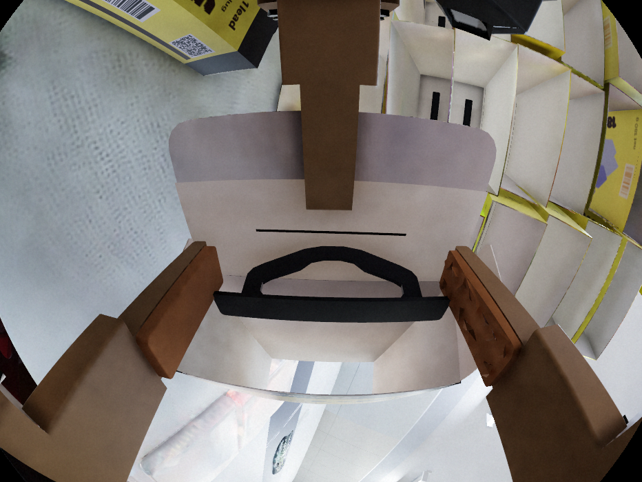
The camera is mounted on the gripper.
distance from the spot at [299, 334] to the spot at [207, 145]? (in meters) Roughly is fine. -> ~0.14 meters
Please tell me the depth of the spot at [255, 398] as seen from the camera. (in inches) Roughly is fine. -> Approximately 11 inches.
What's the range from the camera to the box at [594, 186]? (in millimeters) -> About 120 millimeters from the camera.
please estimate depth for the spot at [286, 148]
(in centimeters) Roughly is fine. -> Around 7 centimeters.
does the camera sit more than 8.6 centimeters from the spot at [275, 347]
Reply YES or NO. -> YES
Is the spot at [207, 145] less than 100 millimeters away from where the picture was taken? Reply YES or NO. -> YES
